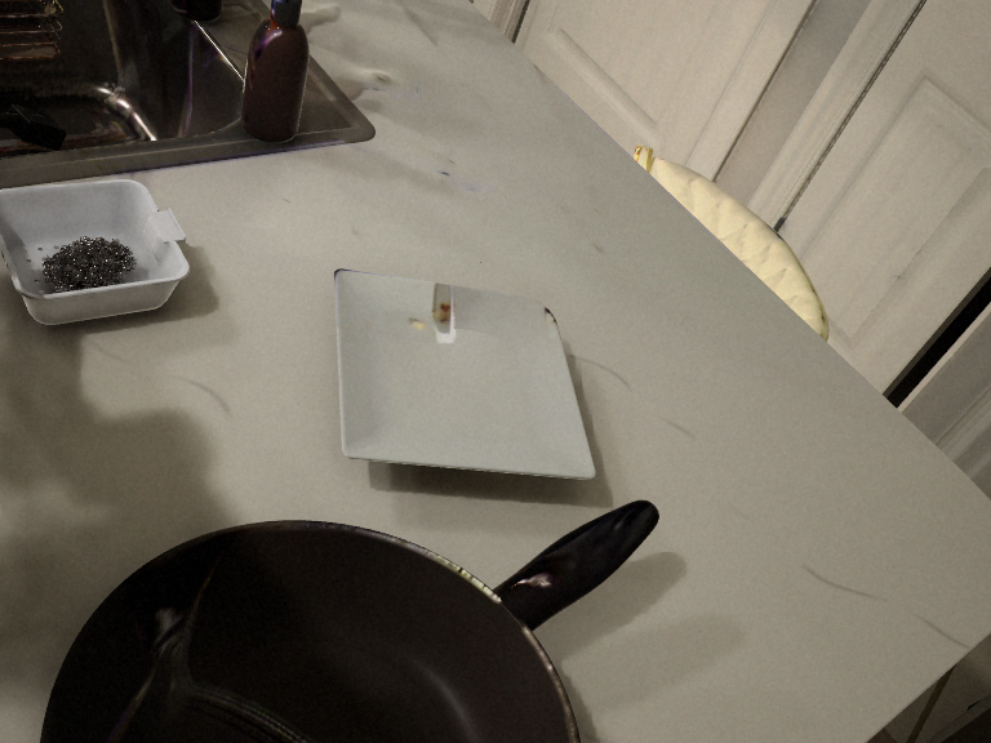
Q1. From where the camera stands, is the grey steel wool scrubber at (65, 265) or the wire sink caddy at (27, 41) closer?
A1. The grey steel wool scrubber

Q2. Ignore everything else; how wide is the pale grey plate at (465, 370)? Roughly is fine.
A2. 0.19 meters

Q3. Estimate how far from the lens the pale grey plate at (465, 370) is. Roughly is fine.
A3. 0.81 meters

